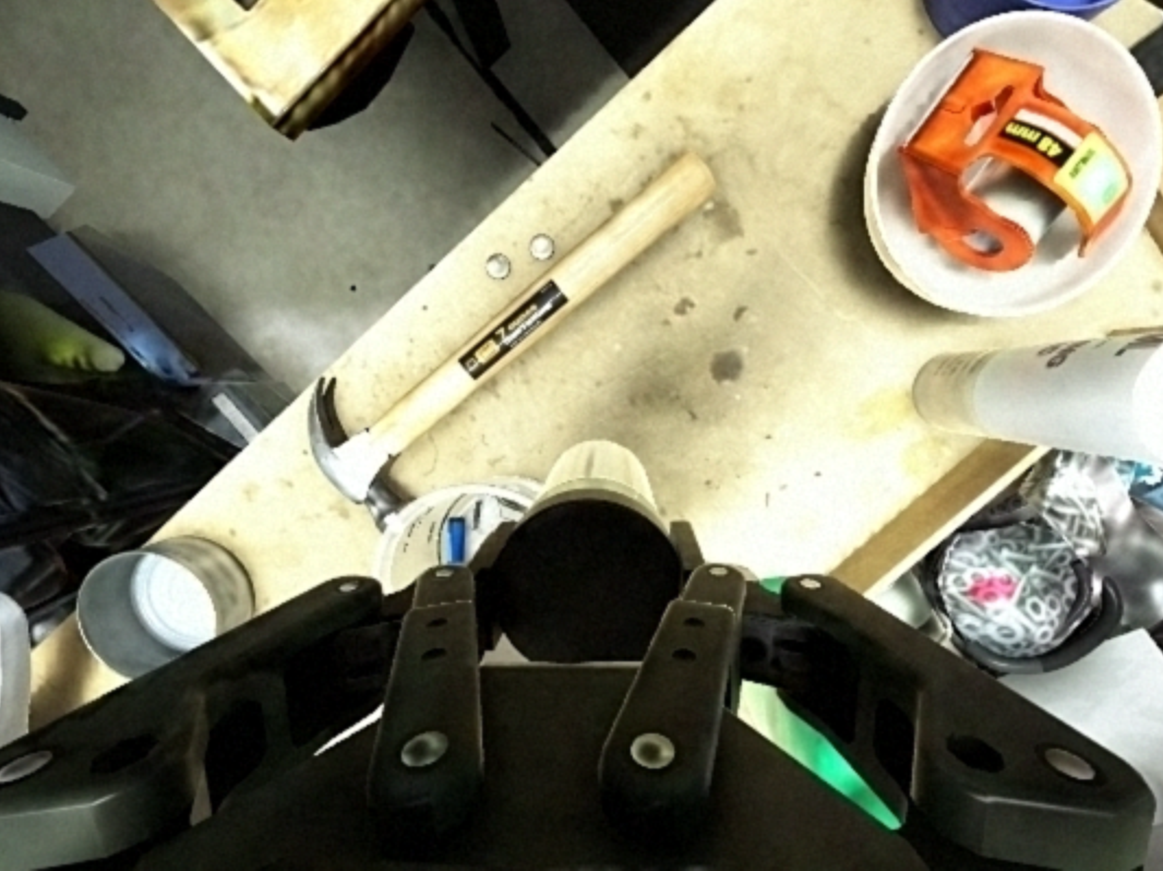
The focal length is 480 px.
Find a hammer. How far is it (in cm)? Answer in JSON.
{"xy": [666, 206], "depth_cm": 27.2}
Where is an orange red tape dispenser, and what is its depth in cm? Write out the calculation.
Position in the image: (1006, 169)
Endpoints: (927, 109), (1101, 239)
Size in pixels = √((1101 - 927)² + (239 - 109)²) = 217 px
Physical size ≈ 10.8 cm
Depth = focal length · physical size / size in pixels = 480 · 10.8 / 217 = 23.9 cm
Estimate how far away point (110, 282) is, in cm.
87.8
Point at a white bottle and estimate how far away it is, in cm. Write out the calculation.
Position in the image: (1054, 387)
Endpoints: (1093, 338), (1093, 454)
Size in pixels = 454 - 338 = 116 px
Physical size ≈ 4.7 cm
Depth = focal length · physical size / size in pixels = 480 · 4.7 / 116 = 19.4 cm
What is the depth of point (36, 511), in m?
0.59
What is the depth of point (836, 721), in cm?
9.3
